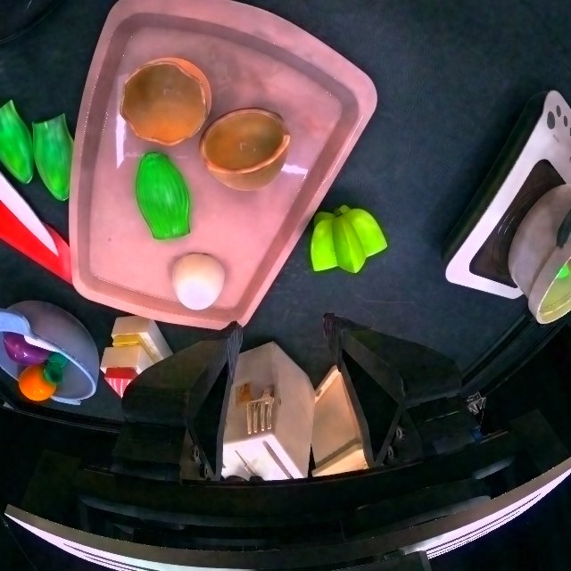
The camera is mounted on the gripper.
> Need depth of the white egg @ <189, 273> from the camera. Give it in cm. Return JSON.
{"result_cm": 18.6}
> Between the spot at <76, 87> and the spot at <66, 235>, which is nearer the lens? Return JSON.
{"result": "spot at <76, 87>"}
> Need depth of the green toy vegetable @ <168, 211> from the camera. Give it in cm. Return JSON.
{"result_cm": 15.9}
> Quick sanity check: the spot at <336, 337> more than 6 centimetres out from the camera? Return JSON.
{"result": true}
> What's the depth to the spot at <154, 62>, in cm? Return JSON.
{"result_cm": 8.5}
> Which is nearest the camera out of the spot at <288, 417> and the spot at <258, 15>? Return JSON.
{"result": "spot at <258, 15>"}
